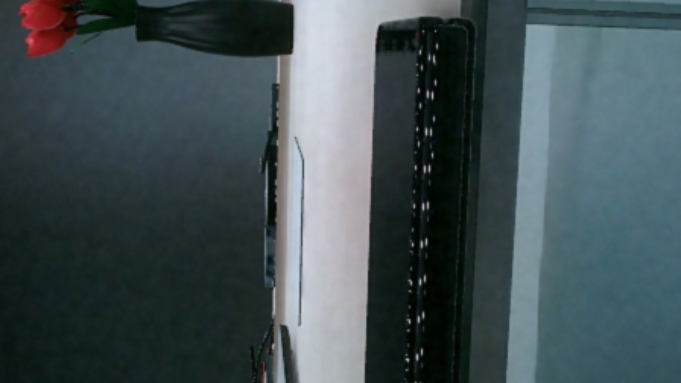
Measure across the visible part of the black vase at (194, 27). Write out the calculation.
Physical size ≈ 19.9 cm
Edge pixels: (135, 27), (293, 27)
Size in the image = 293 - 135 = 158 px
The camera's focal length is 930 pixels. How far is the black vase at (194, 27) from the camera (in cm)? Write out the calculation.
Depth = focal length · physical size / size in the image = 930 · 19.9 / 158 = 117.1 cm
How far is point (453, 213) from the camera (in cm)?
19.0
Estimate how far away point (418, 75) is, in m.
0.19
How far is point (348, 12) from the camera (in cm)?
46.5
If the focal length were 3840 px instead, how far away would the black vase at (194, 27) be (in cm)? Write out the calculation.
Depth = focal length · physical size / size in the image = 3840 · 19.9 / 158 = 483.6 cm
